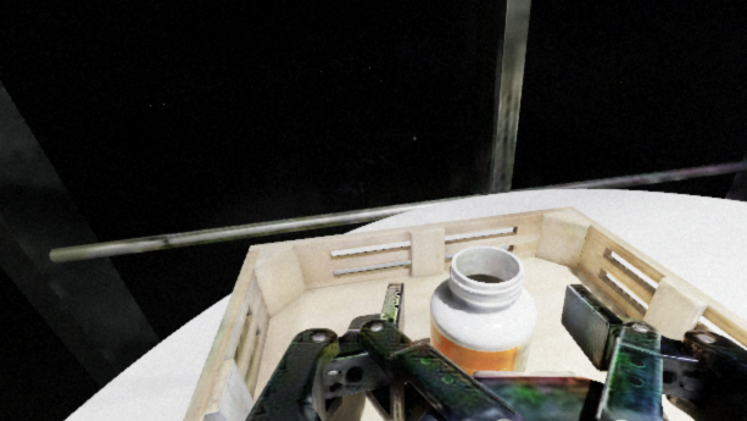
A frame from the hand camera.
Q: Find: distance between gripper tips and pixel (162, 389). (in m)
A: 0.217 m.
Q: Please report the distance between the fingertips and pixel (516, 234). (in m)
A: 0.168 m.
